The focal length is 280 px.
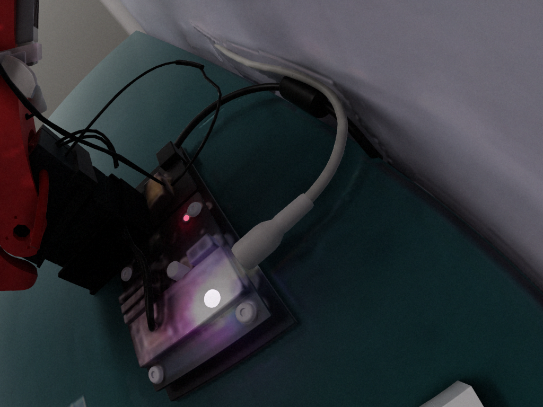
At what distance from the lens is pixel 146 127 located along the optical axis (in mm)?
198

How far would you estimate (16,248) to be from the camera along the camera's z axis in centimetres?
8.4

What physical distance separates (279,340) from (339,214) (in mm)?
48

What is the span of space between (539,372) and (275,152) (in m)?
0.13

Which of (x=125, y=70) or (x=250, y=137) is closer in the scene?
(x=250, y=137)

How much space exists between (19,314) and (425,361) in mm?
296

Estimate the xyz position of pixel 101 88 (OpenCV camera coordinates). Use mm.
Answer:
(-272, -184, 365)

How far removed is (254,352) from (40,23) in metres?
1.93

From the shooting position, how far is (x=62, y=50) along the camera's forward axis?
1.16 m

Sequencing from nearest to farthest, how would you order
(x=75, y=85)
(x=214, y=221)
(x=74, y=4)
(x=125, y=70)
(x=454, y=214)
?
(x=454, y=214), (x=214, y=221), (x=125, y=70), (x=74, y=4), (x=75, y=85)

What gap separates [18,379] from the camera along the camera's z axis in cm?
12.8

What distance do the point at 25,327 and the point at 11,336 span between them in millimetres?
43

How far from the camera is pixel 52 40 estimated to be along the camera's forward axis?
42.64 inches

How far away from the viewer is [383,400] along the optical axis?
6.1 cm

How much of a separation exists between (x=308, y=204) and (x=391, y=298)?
0.128ft

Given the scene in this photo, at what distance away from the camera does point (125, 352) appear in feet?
0.34

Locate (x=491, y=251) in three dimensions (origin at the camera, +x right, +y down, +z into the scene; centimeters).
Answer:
(6.8, 1.5, 6.7)

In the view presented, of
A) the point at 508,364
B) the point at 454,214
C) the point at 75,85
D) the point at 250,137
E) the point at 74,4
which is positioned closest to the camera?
the point at 508,364

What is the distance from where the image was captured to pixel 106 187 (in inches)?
4.75

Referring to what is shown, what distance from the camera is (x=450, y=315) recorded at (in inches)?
2.55

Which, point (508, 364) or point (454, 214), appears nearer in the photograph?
point (508, 364)

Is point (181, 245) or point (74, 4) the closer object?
point (181, 245)

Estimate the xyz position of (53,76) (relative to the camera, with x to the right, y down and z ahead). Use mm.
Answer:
(-1326, -774, 1217)
